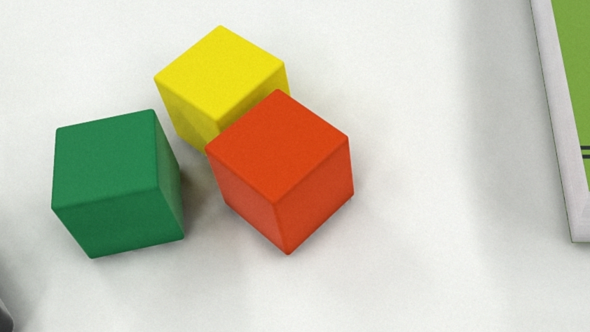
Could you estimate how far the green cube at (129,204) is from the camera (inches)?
Approximately 12.7 inches.

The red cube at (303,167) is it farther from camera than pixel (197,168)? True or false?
false

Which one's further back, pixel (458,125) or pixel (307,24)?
That would be pixel (307,24).

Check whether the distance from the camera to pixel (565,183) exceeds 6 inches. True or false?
true

